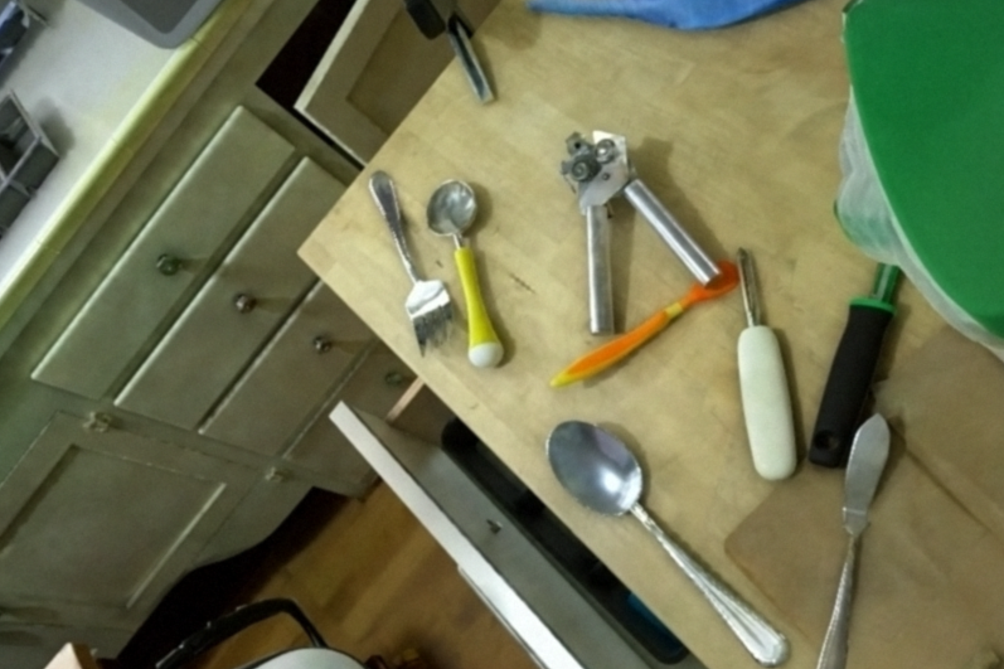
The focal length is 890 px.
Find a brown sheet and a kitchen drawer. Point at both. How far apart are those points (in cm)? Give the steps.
Brown sheet: at (930, 513), depth ~ 56.1 cm
Kitchen drawer: at (228, 193), depth ~ 122.4 cm
Offset in the image plane ~ 76.2 cm
Depth offset = 122.4 - 56.1 = 66.3 cm
Distance = sqrt(offset in the image plane**2 + depth offset**2) = sqrt(76.2**2 + 66.3**2) = 101.0 cm
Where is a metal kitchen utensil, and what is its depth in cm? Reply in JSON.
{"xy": [617, 174], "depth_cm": 69.5}
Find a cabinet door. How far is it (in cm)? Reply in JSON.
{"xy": [100, 531], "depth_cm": 144.9}
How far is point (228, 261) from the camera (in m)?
1.287
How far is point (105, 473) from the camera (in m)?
1.387
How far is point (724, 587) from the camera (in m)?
0.598
